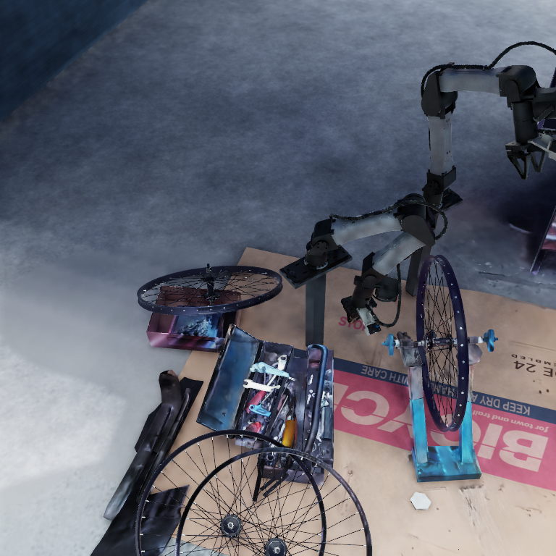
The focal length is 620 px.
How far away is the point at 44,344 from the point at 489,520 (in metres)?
1.58

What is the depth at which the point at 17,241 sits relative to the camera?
2589 millimetres

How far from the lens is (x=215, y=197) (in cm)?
274.9

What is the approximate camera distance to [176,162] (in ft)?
9.62

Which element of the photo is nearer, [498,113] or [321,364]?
[321,364]

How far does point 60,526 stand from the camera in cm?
176.8

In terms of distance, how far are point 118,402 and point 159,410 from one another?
0.18 m

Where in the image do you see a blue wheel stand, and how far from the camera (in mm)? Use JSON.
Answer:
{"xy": [437, 467], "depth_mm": 1810}

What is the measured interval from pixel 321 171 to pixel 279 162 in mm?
208

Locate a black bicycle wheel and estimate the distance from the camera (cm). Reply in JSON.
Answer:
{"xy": [273, 546], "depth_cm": 155.9}

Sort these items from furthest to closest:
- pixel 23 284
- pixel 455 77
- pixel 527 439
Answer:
pixel 23 284 → pixel 527 439 → pixel 455 77

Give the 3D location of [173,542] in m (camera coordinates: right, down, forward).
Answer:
(-0.293, 0.742, 1.729)

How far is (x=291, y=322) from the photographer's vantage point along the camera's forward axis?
224.4 cm

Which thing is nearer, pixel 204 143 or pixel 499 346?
pixel 499 346

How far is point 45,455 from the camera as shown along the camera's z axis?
1922mm

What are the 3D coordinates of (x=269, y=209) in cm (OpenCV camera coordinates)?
(-3.6, -29.8, 268.2)

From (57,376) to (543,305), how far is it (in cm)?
175.9

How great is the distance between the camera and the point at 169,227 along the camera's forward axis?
2.62 m

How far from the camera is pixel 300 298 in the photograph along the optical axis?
7.615 feet

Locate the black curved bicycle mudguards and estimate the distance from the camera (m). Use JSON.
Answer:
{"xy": [163, 436], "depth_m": 1.906}
